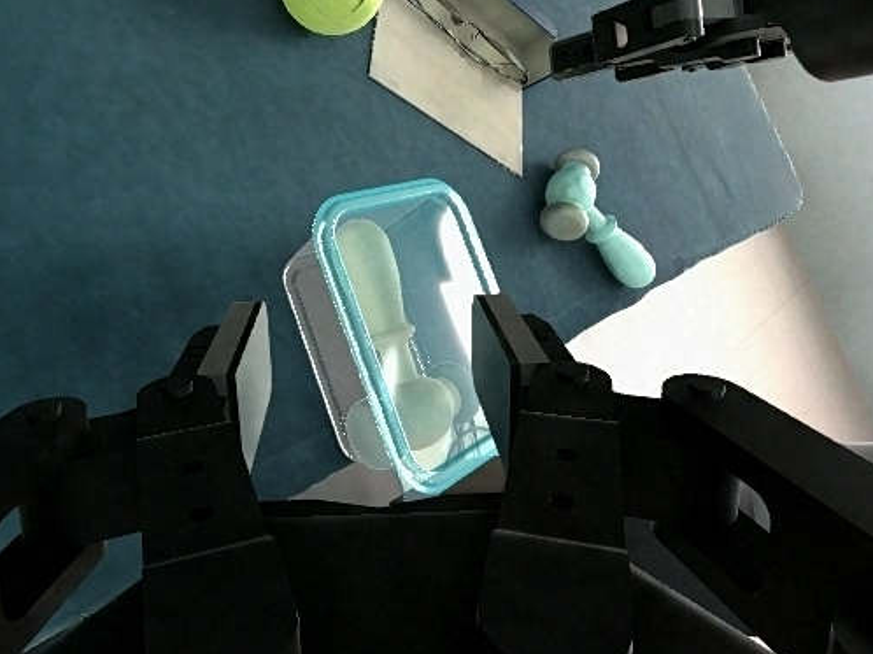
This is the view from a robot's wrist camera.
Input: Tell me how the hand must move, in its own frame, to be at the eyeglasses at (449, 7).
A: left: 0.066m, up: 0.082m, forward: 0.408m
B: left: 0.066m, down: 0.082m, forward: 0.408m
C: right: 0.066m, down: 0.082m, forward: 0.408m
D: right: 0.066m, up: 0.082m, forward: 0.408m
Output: D: right: 0.066m, up: 0.082m, forward: 0.408m
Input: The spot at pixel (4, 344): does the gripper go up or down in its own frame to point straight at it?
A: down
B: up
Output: A: down
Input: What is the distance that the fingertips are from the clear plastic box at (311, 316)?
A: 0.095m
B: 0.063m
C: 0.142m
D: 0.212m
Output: D: 0.212m
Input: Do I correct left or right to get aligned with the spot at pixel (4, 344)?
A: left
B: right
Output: A: left
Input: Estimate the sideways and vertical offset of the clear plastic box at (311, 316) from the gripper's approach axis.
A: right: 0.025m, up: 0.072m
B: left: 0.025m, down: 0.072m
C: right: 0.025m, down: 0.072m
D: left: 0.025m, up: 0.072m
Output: B: left: 0.025m, down: 0.072m
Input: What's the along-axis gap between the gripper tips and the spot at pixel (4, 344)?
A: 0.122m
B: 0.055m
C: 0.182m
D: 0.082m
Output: A: 0.122m
